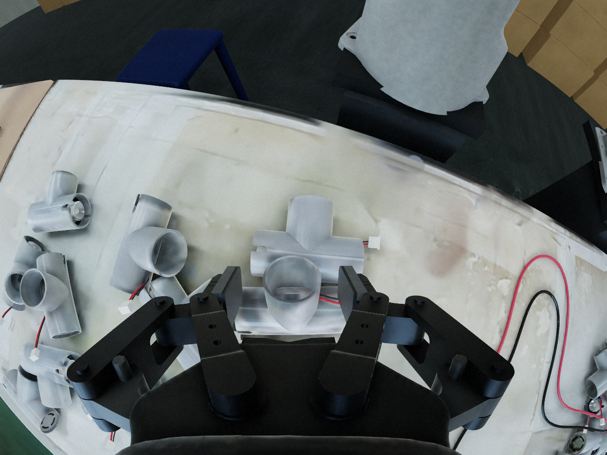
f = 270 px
Give an estimate of the distance between the grey housing near (60, 193) and pixel (319, 343).
1) 26.2 cm 2) 13.2 cm 3) 52.2 cm
1) 26.2 cm
Where along the depth axis is the grey housing near (60, 193), counting from the camera?
1) 12.2 cm 2) 8.3 cm 3) 26.6 cm 4) 18.0 cm
4) 18.0 cm
Could you estimate how far pixel (475, 298) is from the camera?
1) 56.4 cm 2) 19.7 cm 3) 11.7 cm 4) 33.4 cm
2) 19.7 cm
Taking 30 cm as the threshold, is pixel (446, 50) beyond it from the camera?
1) No 2) Yes
1) No
Work out whether pixel (147, 359) or pixel (193, 91) is the more distant one.
1) pixel (193, 91) 2) pixel (147, 359)
1) pixel (193, 91)
What's the depth to pixel (392, 47)?
1) 9.2 cm 2) 19.8 cm
2) 19.8 cm
Along the viewing direction, how far away is pixel (523, 220)?
1) 22.0 cm 2) 6.7 cm 3) 3.7 cm 4) 12.1 cm
1) 22.0 cm
